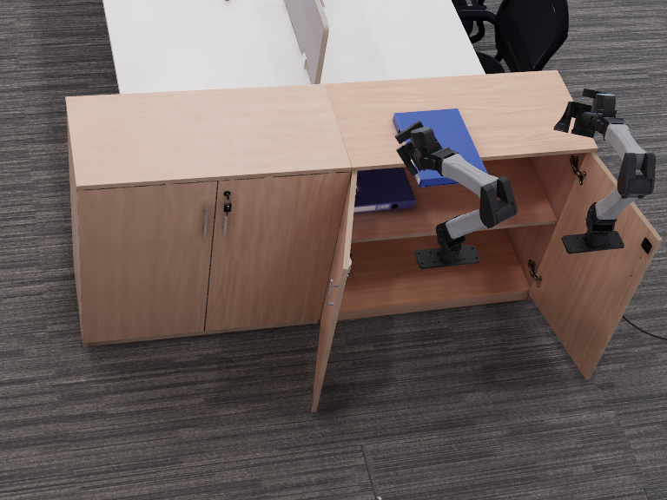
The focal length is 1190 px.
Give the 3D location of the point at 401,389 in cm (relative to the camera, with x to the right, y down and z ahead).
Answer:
(25.5, 52.2, 445.3)

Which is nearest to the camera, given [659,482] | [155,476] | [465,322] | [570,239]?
[570,239]

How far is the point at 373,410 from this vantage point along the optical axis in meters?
4.375

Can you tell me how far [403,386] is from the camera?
4462mm

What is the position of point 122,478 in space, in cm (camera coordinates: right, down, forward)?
(-71.9, 78.1, 405.6)

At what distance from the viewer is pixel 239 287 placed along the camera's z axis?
428.1 cm

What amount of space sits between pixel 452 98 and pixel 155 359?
144.1cm

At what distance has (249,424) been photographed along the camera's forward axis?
426.5 centimetres

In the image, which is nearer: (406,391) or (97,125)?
(97,125)

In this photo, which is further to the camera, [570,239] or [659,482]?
[659,482]

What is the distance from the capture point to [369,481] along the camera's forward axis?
4180 mm

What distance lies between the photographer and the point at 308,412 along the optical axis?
433.0 centimetres

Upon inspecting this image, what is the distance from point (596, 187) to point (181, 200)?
145.1 cm

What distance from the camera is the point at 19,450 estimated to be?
4.073 m

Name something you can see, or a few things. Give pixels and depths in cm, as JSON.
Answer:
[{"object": "closed cabinet door", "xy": [157, 295], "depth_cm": 421.0}]

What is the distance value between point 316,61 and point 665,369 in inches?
72.35

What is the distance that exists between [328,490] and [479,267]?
1.183 meters

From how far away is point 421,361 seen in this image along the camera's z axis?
4549 millimetres
